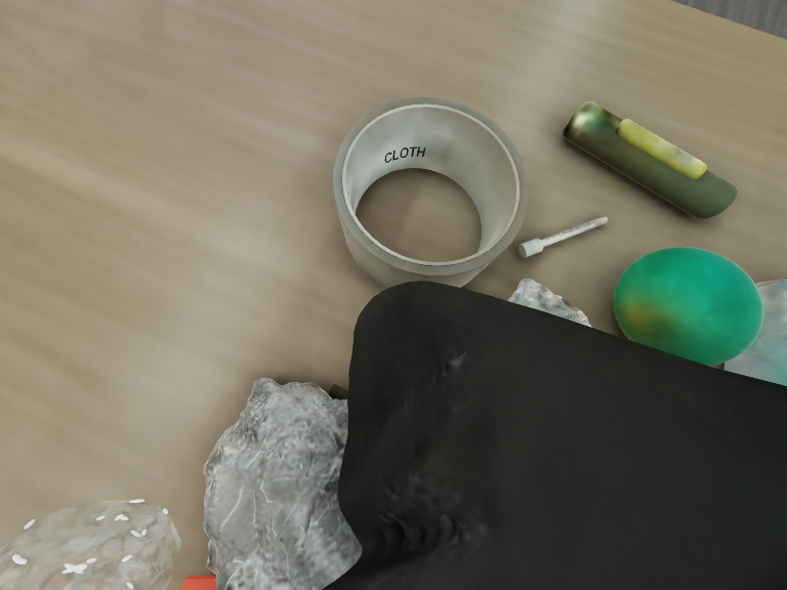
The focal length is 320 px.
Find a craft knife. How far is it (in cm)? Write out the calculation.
Pixel: (582, 128)
Opposite edges: (573, 113), (728, 207)
Apparent size = √((728 - 573)² + (207 - 113)²) = 181 px
Actual size ≈ 9.8 cm
Depth = focal length × actual size / apparent size = 320 × 9.8 / 181 = 17.3 cm
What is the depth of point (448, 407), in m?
0.07
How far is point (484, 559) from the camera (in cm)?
6.5
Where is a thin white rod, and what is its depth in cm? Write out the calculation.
Pixel: (537, 246)
Opposite edges: (519, 252), (607, 218)
Apparent size = √((607 - 519)² + (252 - 218)²) = 94 px
Actual size ≈ 5.6 cm
Depth = focal length × actual size / apparent size = 320 × 5.6 / 94 = 19.1 cm
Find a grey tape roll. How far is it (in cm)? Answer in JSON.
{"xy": [468, 156], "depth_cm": 16.8}
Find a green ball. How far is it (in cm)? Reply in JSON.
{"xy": [677, 313], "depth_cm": 14.1}
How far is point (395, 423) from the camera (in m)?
0.09
